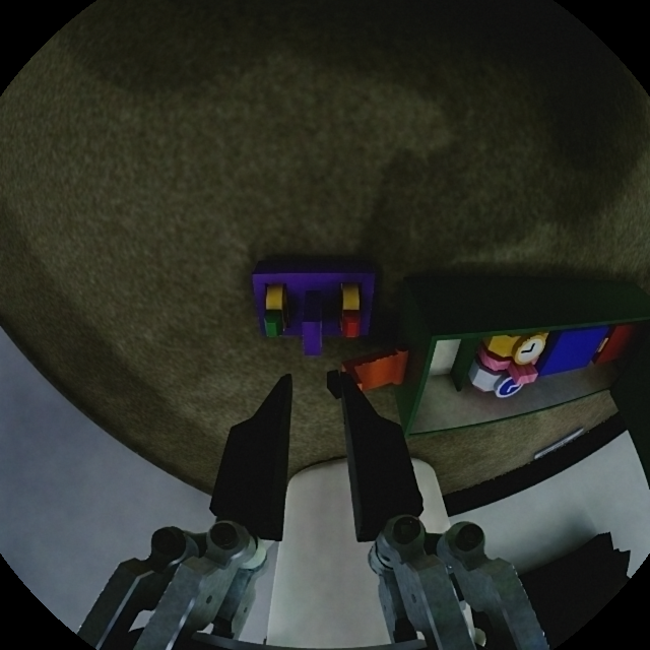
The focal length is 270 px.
- How far apart are the white watch at (478, 372) and the ruby ring at (347, 301) in real space, point to point? (Unit: centimetres) Number only.
= 10.5
- Estimate depth: the emerald ring at (272, 316). (Unit: centimetres) Number only.
= 12.8
- Of the two, the ring holder at (303, 291) and the white watch at (478, 372), which one is farther back?
= white watch
- Could you check if the surface at (364, 565) is closer to the camera than 30 centimetres? (yes/no)
= yes
- What's the range from the camera to the surface at (451, 414)? (Unit: centimetres) Number only.
= 17.0
- How far from the camera would you say the ruby ring at (347, 301) is? (Unit: centimetres) Number only.
= 13.3
- how far away is the ring holder at (303, 291) from the emerald ring at (272, 316)
(Unit: centimetres) Number only.
= 2.2
